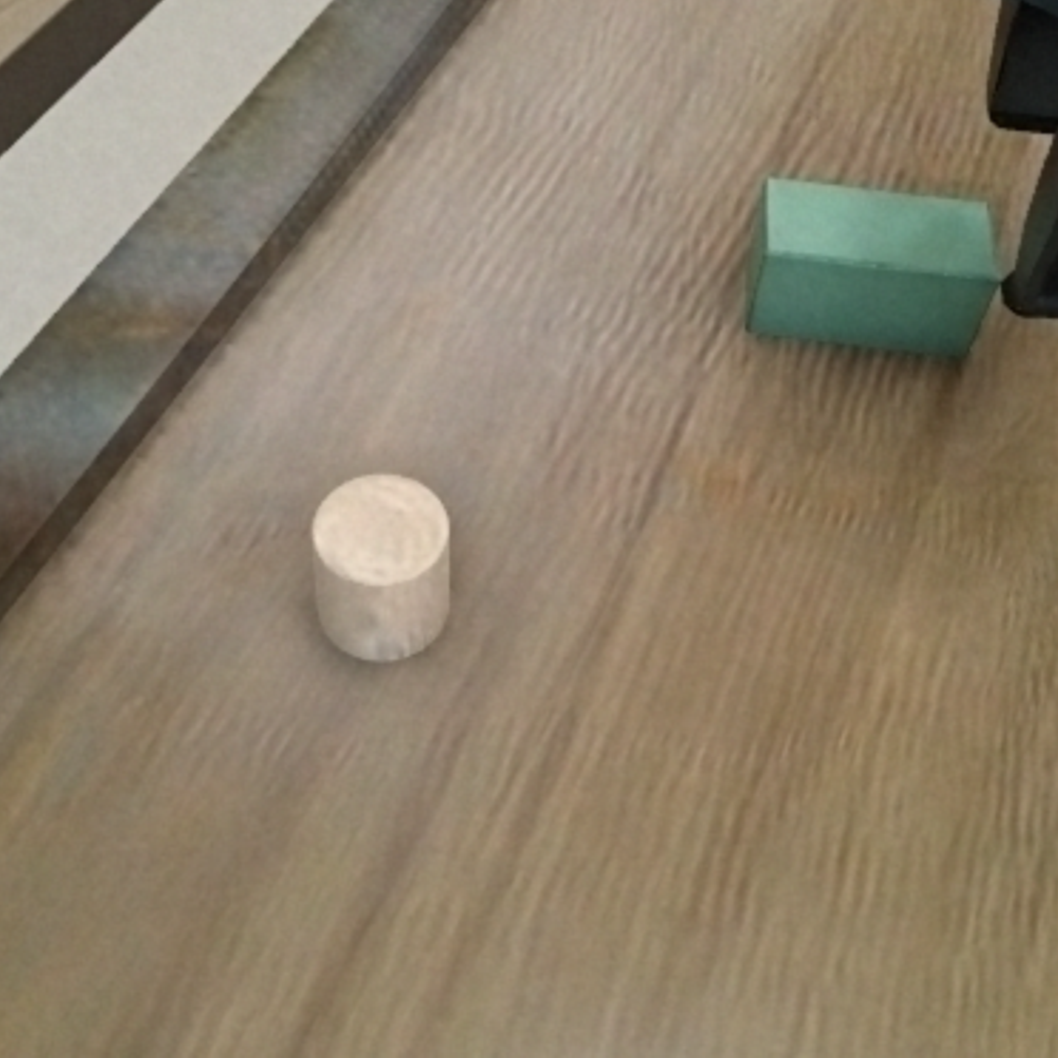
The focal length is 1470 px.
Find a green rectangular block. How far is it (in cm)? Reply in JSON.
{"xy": [902, 300], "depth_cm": 38.2}
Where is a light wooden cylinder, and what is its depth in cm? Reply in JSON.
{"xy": [405, 547], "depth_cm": 31.0}
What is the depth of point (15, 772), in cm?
30.5
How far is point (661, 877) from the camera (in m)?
0.301
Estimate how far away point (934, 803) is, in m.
0.316
